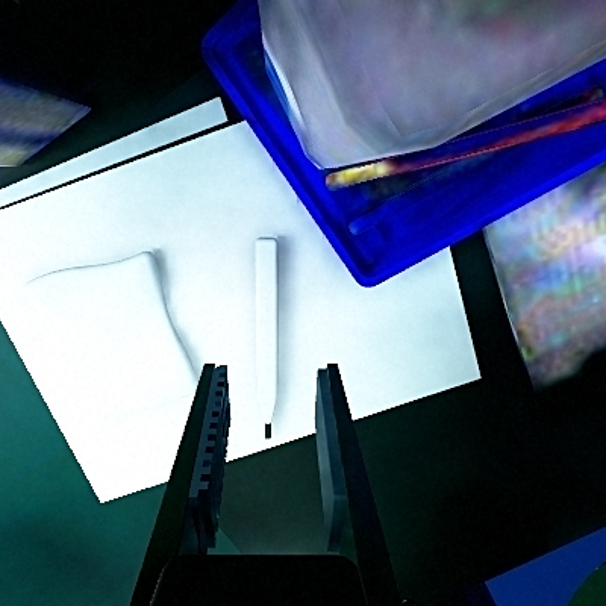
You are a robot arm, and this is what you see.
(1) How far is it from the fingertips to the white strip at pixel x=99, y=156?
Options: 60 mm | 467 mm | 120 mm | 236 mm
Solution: 120 mm
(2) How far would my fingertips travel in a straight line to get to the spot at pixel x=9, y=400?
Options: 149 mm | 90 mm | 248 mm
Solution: 149 mm
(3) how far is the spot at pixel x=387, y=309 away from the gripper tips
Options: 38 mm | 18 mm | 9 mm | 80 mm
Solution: 80 mm
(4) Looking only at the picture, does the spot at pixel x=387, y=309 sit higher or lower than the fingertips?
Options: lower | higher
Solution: higher
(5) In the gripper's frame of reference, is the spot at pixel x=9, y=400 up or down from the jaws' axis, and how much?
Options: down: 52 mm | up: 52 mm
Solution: down: 52 mm
